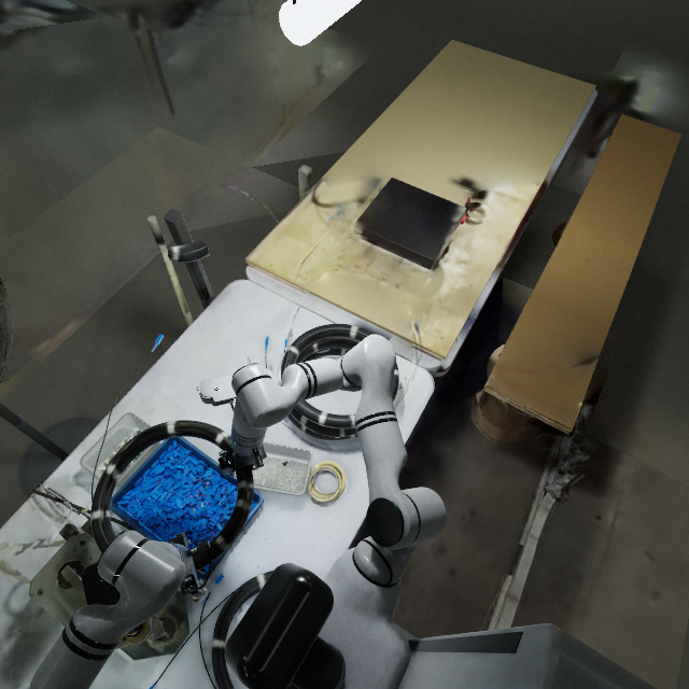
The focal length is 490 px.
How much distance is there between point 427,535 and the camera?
0.735m

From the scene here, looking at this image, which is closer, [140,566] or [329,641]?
[140,566]

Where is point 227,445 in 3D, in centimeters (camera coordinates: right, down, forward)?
(-23.0, 19.8, 95.7)

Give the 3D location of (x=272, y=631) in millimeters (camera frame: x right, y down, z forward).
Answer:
(-88, 353, 598)

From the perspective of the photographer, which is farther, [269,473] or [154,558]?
[269,473]

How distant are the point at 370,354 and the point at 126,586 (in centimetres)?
45.2

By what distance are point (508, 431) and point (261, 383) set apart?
1.724 meters

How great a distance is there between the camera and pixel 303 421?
1283 millimetres

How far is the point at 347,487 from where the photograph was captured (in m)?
1.275

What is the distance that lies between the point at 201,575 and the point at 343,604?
55.5cm

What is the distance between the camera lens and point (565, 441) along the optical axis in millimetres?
2131

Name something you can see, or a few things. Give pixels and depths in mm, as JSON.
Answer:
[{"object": "black wire coil", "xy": [240, 595], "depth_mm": 1114}, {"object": "blue tray", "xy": [117, 498], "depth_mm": 1216}]

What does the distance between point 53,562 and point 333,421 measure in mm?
653

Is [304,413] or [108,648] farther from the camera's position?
[304,413]

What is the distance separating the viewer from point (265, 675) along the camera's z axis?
57.9 cm

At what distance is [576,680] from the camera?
0.908 ft

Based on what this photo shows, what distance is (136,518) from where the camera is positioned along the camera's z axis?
1201 millimetres

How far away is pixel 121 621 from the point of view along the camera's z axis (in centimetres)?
52.0
